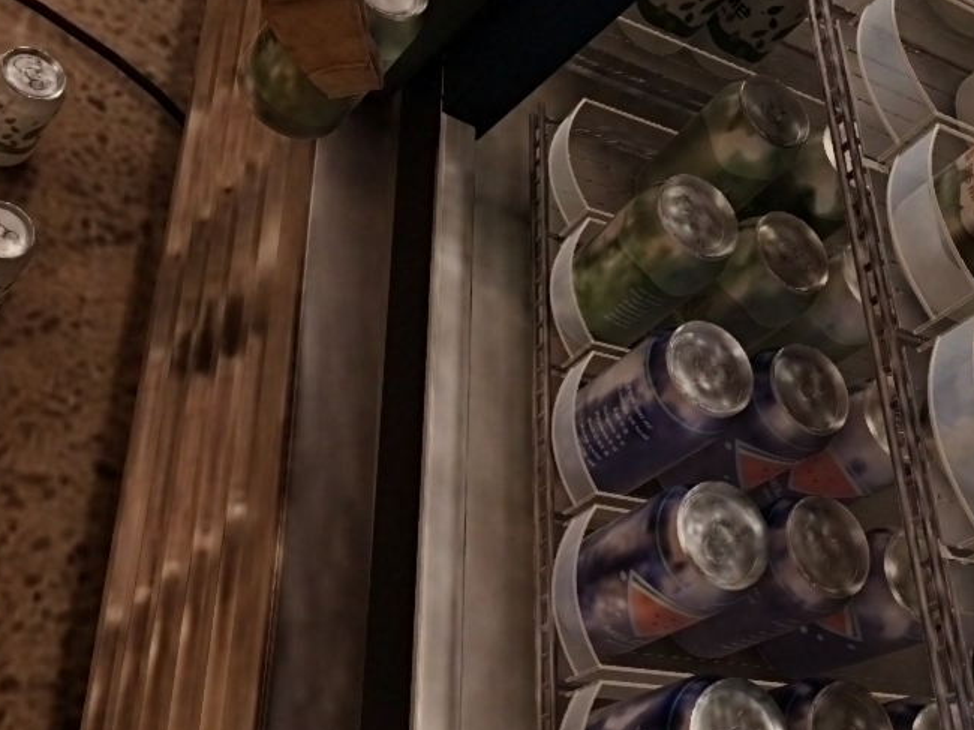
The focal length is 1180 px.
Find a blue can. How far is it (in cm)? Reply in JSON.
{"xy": [645, 430], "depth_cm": 61.9}
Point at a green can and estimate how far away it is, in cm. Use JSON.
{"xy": [649, 242], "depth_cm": 65.0}
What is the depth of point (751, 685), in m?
0.543
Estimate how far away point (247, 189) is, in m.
0.900
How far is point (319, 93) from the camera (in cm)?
64.7
